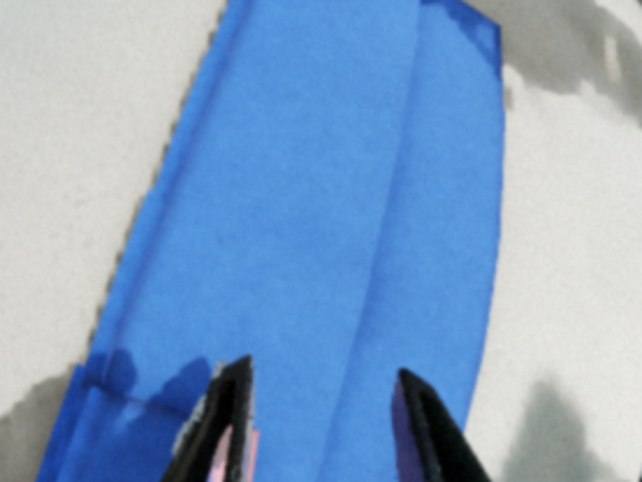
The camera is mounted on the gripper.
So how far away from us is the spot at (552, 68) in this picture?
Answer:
0.352 m
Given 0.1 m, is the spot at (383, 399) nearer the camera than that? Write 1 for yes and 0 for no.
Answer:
0
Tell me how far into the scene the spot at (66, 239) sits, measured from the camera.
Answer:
0.176 m
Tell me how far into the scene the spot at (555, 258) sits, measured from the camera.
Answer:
0.299 m
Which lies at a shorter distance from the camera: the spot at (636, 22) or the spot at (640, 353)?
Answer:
the spot at (640, 353)
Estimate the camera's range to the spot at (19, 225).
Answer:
0.169 m
